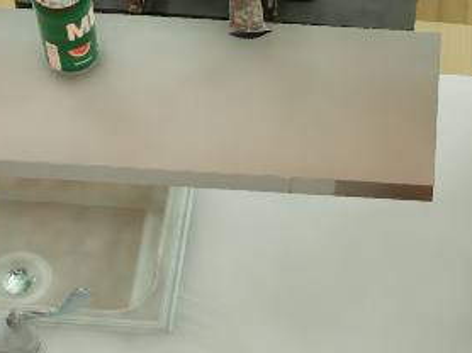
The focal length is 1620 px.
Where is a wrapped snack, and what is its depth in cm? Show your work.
Location: (248, 19)
Opposite edges: (229, 19), (262, 19)
Apparent size = 262 - 229 = 33 px
Physical size ≈ 3.4 cm
Distance from the camera = focal length · physical size / apparent size = 1620 · 3.4 / 33 = 166.9 cm
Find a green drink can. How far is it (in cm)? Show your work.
Location: (75, 17)
Opposite edges: (41, 39), (96, 29)
Apparent size = √((96 - 41)² + (39 - 29)²) = 56 px
Physical size ≈ 5.6 cm
Distance from the camera = focal length · physical size / apparent size = 1620 · 5.6 / 56 = 162.0 cm
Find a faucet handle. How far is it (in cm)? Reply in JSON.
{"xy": [75, 296], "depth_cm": 197.5}
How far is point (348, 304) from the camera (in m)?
2.093
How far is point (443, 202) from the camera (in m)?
2.194
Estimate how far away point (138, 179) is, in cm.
158.9
